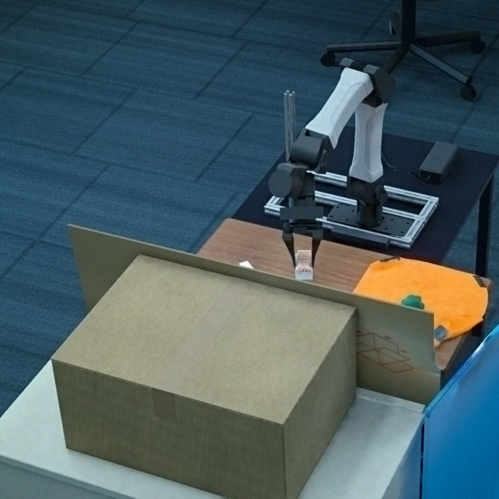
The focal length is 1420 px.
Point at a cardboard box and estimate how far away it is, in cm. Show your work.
Position in the image: (193, 361)
Edges: (61, 345), (345, 416)
Span in pixels = √((345 − 61)² + (416 − 345)²) = 293 px
Actual span ≈ 59.6 cm
Depth = focal length × actual span / span in pixels = 1420 × 59.6 / 293 = 288.8 cm
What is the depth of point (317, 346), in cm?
278.7
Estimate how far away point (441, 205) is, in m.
3.486
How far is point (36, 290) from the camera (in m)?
4.490
